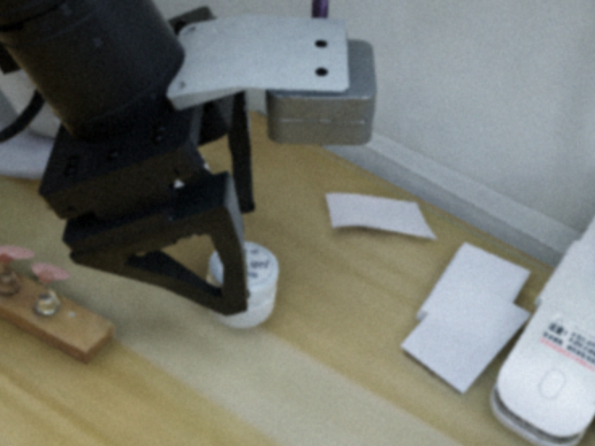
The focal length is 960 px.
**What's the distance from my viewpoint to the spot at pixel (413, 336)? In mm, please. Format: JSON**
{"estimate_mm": 471}

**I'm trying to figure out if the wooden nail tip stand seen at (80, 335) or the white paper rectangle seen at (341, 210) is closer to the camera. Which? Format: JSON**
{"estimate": "wooden nail tip stand"}

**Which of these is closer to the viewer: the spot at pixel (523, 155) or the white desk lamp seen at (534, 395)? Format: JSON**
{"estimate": "white desk lamp seen at (534, 395)"}

